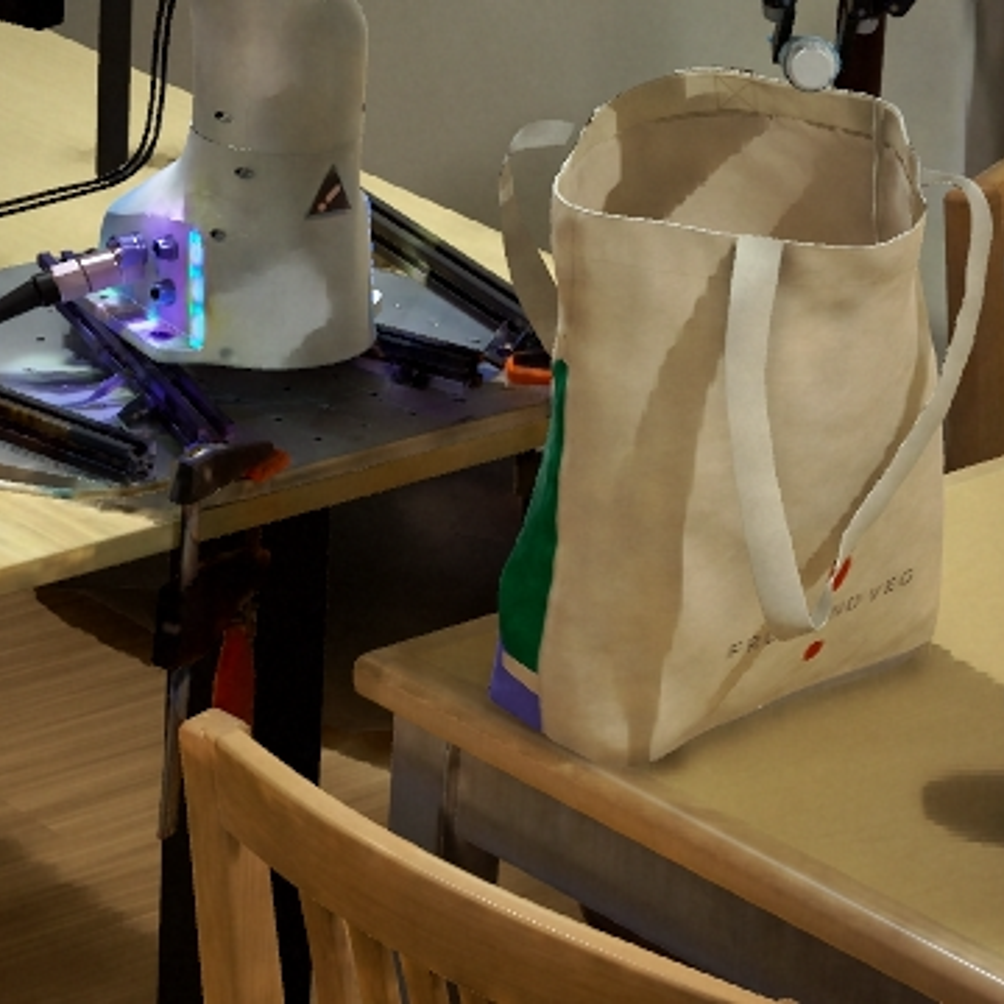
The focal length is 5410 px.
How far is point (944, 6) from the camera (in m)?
4.658
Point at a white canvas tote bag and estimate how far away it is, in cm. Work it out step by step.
Position in the image: (679, 358)
Edge pixels: (734, 722), (748, 69)
Size in the image = sqrt((748 - 734)**2 + (722 - 69)**2) = 653 px
Physical size ~ 40.4 cm
Distance = focal length * physical size / size in the image = 5410 * 40.4 / 653 = 334.7 cm
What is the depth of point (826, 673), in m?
3.290
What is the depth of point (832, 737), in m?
3.247
